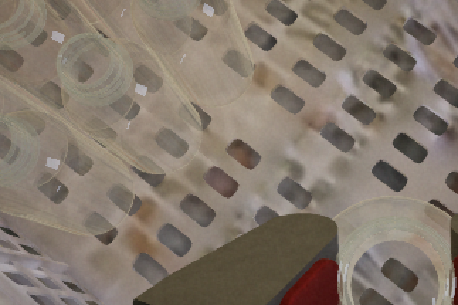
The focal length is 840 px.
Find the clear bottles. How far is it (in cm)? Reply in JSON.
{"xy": [17, 182], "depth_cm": 39.1}
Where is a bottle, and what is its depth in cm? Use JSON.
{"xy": [176, 2], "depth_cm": 40.5}
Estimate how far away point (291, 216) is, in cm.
20.8
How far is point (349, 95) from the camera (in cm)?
56.2
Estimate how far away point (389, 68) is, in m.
0.563
